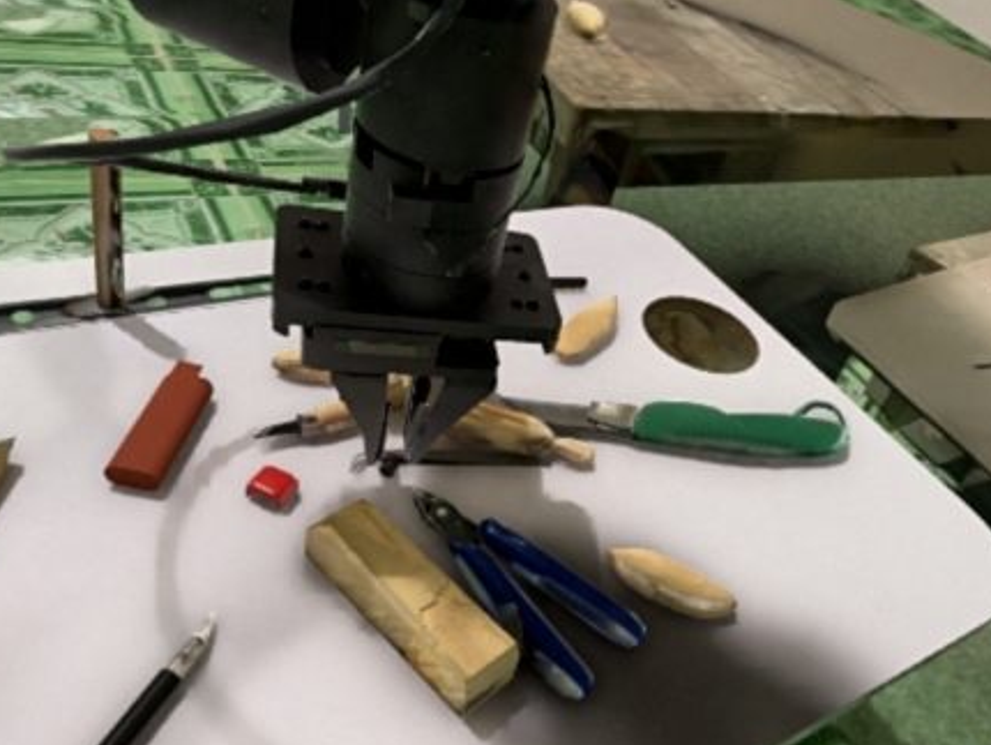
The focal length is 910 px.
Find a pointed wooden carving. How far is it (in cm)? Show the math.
Location: (704, 603)
Edge pixels: (606, 551), (730, 613)
Size in the image = sqrt((730 - 606)^2 + (613 - 551)^2) = 139 px
Physical size: about 6.3 cm
Depth = focal length * physical size / size in the image = 910 * 6.3 / 139 = 41.2 cm
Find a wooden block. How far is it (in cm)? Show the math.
Location: (369, 580)
Edge pixels: (329, 515), (495, 689)
Size in the image = sqrt((495 - 329)^2 + (689 - 515)^2) = 240 px
Physical size: about 9.7 cm
Depth = focal length * physical size / size in the image = 910 * 9.7 / 240 = 36.8 cm
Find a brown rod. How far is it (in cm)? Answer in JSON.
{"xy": [102, 222], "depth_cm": 41.2}
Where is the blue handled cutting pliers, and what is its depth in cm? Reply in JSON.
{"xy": [545, 649], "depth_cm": 36.6}
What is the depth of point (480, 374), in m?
0.341
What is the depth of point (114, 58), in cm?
112.6
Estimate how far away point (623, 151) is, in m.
0.724
